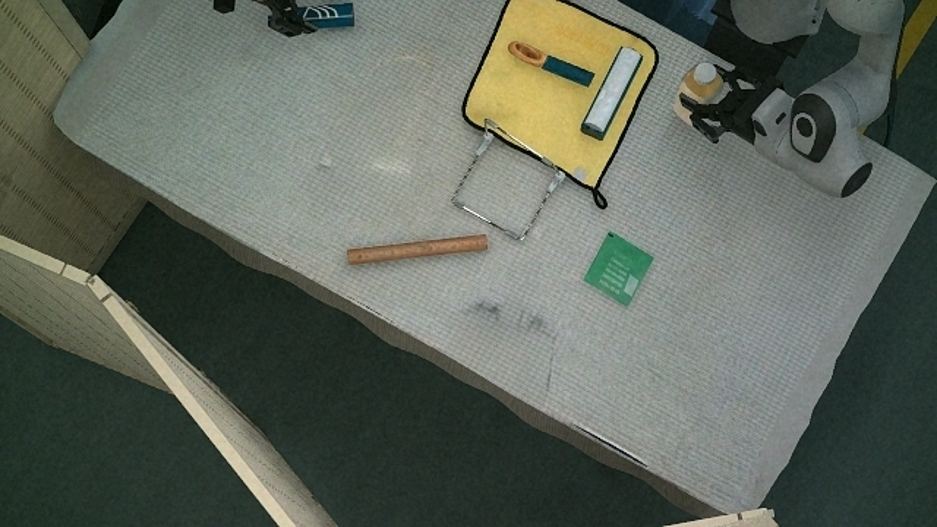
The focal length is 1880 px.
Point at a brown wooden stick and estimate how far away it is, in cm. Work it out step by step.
Location: (393, 249)
Opposite edges: (348, 257), (487, 241)
Size in pixels = sqrt((487 - 348)**2 + (257 - 241)**2) = 140 px
Physical size ~ 23.5 cm
Depth = focal length * physical size / size in pixels = 1880 * 23.5 / 140 = 315.6 cm
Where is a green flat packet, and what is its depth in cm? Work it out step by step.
Location: (625, 264)
Opposite edges: (604, 294), (631, 244)
Size in pixels = sqrt((631 - 604)**2 + (294 - 244)**2) = 57 px
Physical size ~ 9.8 cm
Depth = focal length * physical size / size in pixels = 1880 * 9.8 / 57 = 323.2 cm
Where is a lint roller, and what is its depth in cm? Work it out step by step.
Location: (596, 113)
Opposite edges: (593, 128), (632, 49)
Size in pixels = sqrt((632 - 593)**2 + (128 - 49)**2) = 88 px
Physical size ~ 15.5 cm
Depth = focal length * physical size / size in pixels = 1880 * 15.5 / 88 = 331.1 cm
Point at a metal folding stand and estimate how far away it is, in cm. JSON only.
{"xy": [557, 179], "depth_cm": 319.7}
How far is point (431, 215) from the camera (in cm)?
319.0
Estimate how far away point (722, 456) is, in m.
3.11
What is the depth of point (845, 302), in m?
3.18
